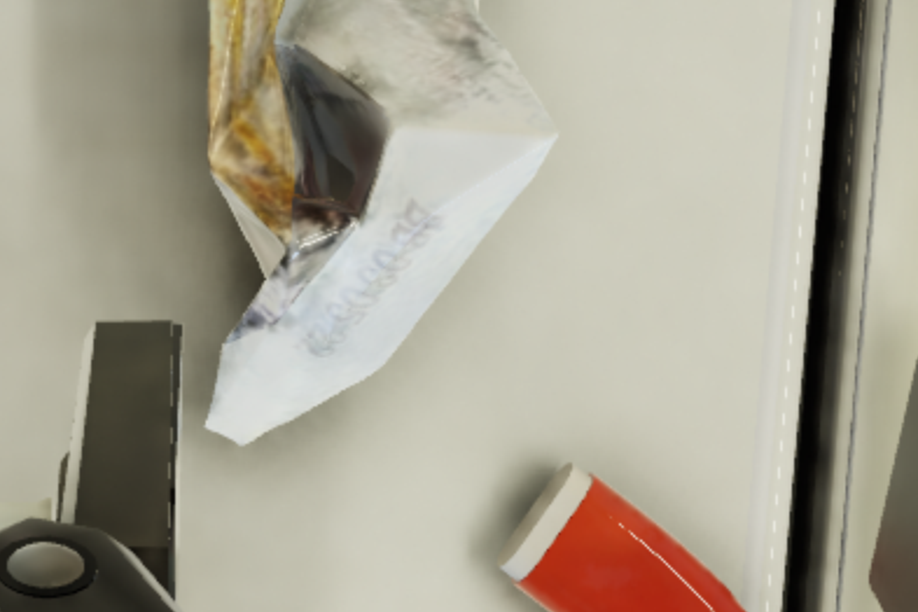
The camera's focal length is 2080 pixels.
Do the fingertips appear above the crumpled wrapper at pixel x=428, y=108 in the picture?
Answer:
no
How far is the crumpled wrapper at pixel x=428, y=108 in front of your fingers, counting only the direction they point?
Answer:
43mm
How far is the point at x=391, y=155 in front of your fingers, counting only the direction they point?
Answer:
41mm
